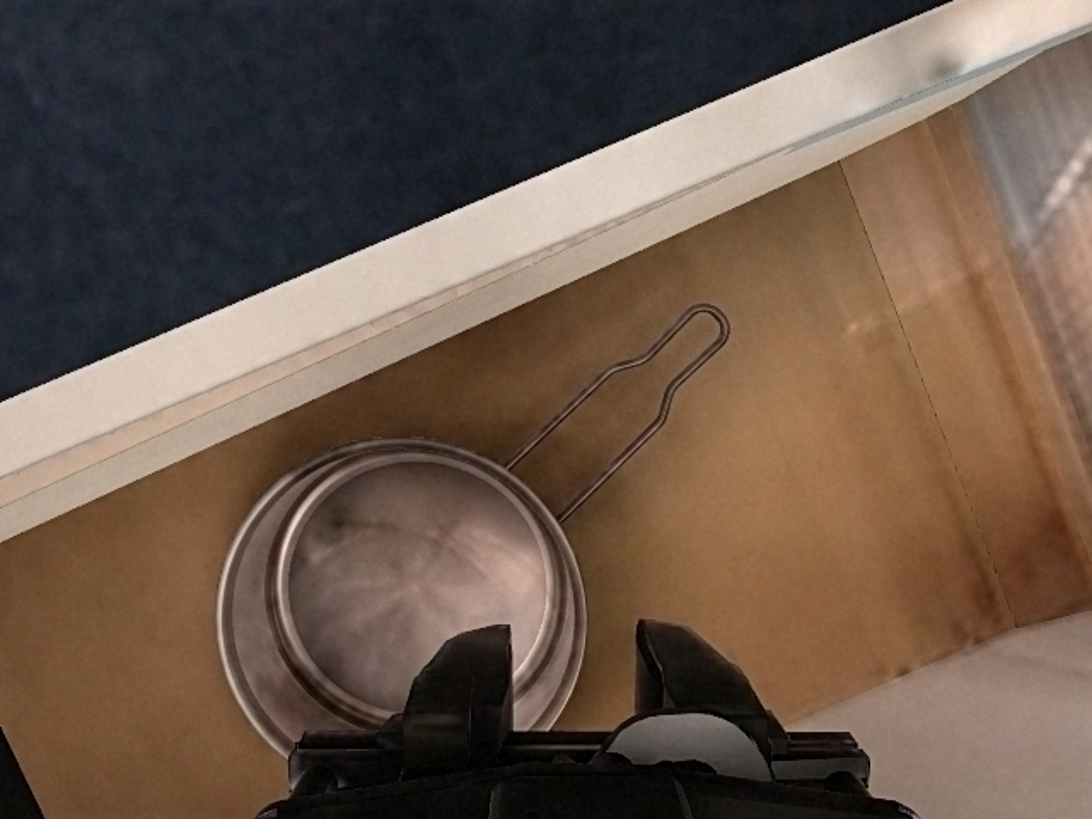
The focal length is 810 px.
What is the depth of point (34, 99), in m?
0.666
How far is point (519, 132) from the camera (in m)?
0.672
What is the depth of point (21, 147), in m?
0.668
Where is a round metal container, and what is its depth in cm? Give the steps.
Pixel: (348, 536)
Edge pixels: (454, 443), (561, 713)
Span in the image = √((561 − 454)² + (713 − 443)²) = 290 px
Actual span ≈ 7.7 cm
Distance = focal length × actual span / span in the image = 810 × 7.7 / 290 = 21.5 cm
